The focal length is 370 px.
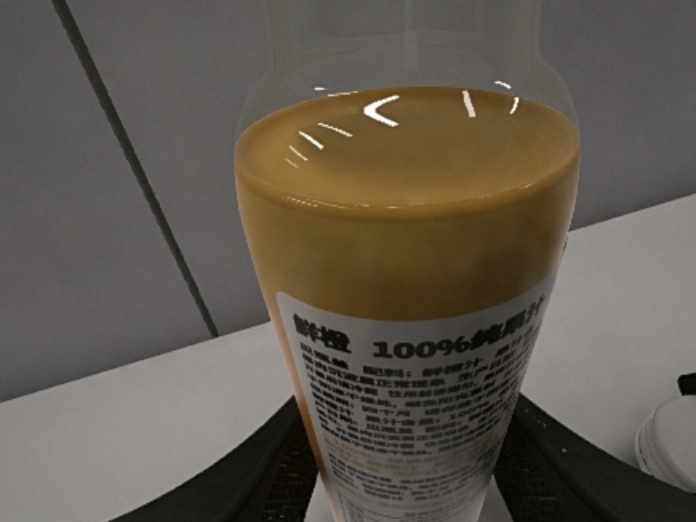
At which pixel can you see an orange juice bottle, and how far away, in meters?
[410,373], 0.049 meters

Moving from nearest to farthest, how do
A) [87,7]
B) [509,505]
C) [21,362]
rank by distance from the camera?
[509,505], [87,7], [21,362]

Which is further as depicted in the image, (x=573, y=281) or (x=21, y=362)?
(x=573, y=281)

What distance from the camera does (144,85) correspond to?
15.0 centimetres

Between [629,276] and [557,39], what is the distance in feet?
0.496

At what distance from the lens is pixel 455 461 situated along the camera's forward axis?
0.219ft

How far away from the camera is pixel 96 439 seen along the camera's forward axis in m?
0.185

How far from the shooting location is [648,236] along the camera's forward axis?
25.9 cm

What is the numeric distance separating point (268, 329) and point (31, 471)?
12.1 cm

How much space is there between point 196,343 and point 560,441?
0.208m

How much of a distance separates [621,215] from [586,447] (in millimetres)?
289

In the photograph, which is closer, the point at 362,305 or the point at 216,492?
the point at 362,305

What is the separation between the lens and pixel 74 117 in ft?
0.491

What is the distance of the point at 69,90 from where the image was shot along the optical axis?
0.145 m

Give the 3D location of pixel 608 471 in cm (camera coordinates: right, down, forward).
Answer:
(4.7, 3.8, 6.4)

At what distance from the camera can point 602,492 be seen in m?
0.058

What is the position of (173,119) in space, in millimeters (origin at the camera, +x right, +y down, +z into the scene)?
(-72, -59, 159)

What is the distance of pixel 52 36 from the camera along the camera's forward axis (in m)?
0.135
